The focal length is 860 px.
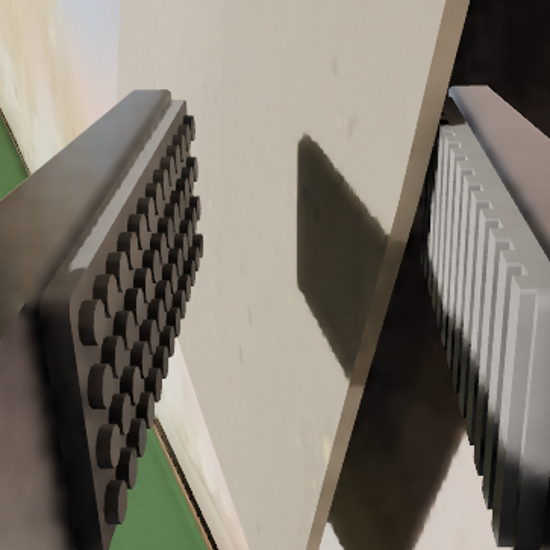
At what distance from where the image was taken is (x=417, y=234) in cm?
14.8

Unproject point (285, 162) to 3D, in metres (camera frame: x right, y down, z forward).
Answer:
(0.002, -0.017, 0.130)

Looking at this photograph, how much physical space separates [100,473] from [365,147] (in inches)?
2.12

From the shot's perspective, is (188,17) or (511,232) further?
(188,17)

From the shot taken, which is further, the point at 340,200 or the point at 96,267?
the point at 340,200

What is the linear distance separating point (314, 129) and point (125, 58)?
0.160 metres

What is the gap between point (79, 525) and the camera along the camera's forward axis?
64 mm

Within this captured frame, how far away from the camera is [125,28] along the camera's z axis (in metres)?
0.256

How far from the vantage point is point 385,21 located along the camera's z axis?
91mm

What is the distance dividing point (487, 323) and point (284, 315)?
3.02 inches

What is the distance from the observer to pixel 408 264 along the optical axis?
0.500ft

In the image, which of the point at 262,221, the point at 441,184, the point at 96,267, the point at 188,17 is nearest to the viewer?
the point at 96,267

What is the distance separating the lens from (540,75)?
0.112 metres

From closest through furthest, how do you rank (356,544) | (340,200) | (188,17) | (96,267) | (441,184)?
(96,267) → (441,184) → (340,200) → (188,17) → (356,544)

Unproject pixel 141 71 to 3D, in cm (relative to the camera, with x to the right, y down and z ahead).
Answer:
(-3.7, -5.6, 23.6)

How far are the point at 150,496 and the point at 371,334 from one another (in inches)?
9.41

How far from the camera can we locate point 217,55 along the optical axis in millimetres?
159

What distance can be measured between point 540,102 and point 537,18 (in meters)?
0.011

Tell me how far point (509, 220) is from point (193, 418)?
0.259m

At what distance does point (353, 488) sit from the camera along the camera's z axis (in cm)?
19.6

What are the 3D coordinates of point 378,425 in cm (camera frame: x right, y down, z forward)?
(2.1, 3.1, 17.8)

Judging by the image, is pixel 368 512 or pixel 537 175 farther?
pixel 368 512

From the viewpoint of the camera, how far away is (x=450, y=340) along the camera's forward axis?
0.086 m
